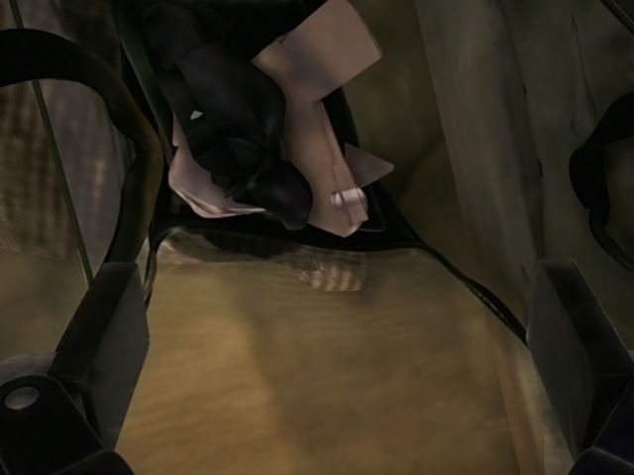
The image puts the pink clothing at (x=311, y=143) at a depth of 70.5 centimetres.
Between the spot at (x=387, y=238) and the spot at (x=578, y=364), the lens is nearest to the spot at (x=578, y=364).
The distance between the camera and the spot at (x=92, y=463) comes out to 8.8 centimetres.
